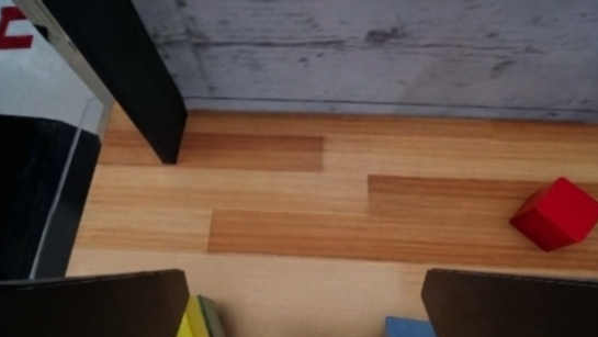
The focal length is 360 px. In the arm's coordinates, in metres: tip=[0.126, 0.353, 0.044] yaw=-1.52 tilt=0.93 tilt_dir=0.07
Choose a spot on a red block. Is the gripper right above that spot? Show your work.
Red block: pixel (546, 227)
Going straight down, the gripper lands at: (305, 304)
Offset right in the picture ~ 0.142 m
Offset up in the picture ~ 0.041 m
Picture right, in the arm's axes = (cos(yaw), sin(yaw)) = (cos(-1.52), sin(-1.52)) = (0.051, -0.999)
Picture up, in the arm's axes = (-sin(yaw), cos(yaw)) = (0.999, 0.051)
Move = offset right * picture right + offset up * picture up = 0.142 * (0.051, -0.999) + 0.041 * (0.999, 0.051) = (0.048, -0.140) m
Goal = tip + move = (0.126, 0.353) + (0.048, -0.140) = (0.174, 0.213) m
Distance to move = sqrt(0.048**2 + (-0.140)**2) = 0.148 m
Lined up (within 0.02 m)? 0.148 >= 0.02, so no
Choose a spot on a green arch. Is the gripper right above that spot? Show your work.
Green arch: pixel (215, 334)
Going straight down, the gripper lands at: (305, 304)
Offset right in the picture ~ -0.048 m
Offset up in the picture ~ -0.017 m
Picture right, in the arm's axes = (cos(yaw), sin(yaw)) = (cos(-1.52), sin(-1.52)) = (0.051, -0.999)
Picture up, in the arm's axes = (-sin(yaw), cos(yaw)) = (0.999, 0.051)
Move = offset right * picture right + offset up * picture up = -0.048 * (0.051, -0.999) + (-0.017) * (0.999, 0.051) = (-0.019, 0.047) m
Goal = tip + move = (0.126, 0.353) + (-0.019, 0.047) = (0.107, 0.400) m
Distance to move = sqrt((-0.019)**2 + 0.047**2) = 0.051 m
Lined up (within 0.02 m)? 0.051 >= 0.02, so no
